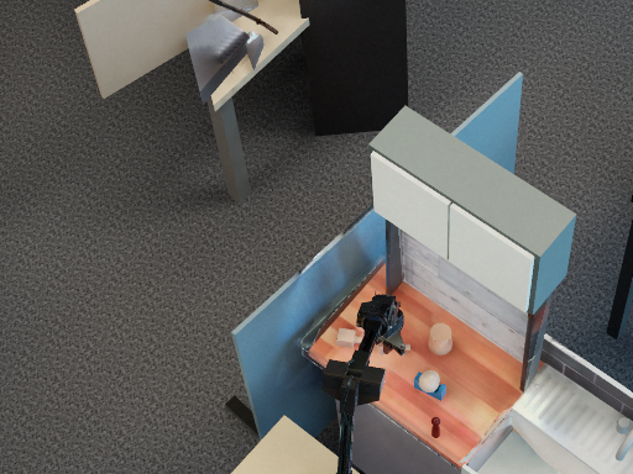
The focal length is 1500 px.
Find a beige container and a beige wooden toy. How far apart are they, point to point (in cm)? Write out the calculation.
Beige container: at (441, 331), depth ~ 284.8 cm
Beige wooden toy: at (350, 337), depth ~ 288.4 cm
Offset in the image plane ~ 17.3 cm
Depth offset = 288.4 - 284.8 = 3.6 cm
Straight-line distance = sqrt(offset in the image plane**2 + depth offset**2) = sqrt(17.3**2 + 3.6**2) = 17.7 cm
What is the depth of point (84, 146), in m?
3.817
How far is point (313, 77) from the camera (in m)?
3.564
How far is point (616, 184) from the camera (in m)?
3.657
